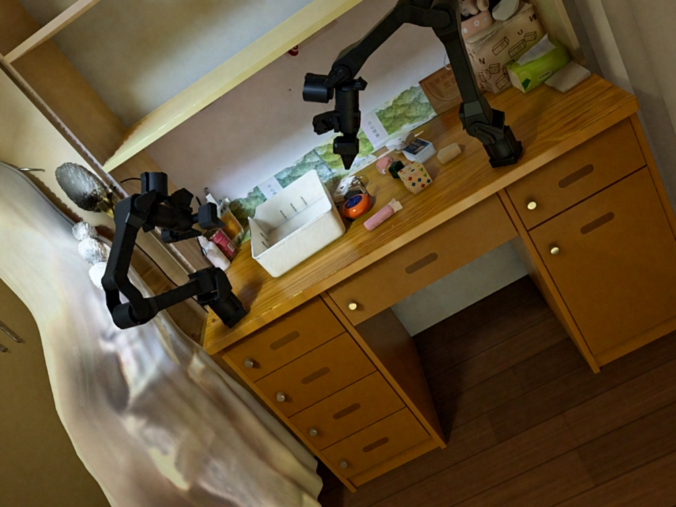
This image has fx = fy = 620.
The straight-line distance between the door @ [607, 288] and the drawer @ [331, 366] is 0.77 m.
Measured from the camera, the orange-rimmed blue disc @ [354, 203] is 1.68 m away.
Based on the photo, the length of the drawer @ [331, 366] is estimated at 0.30 m.
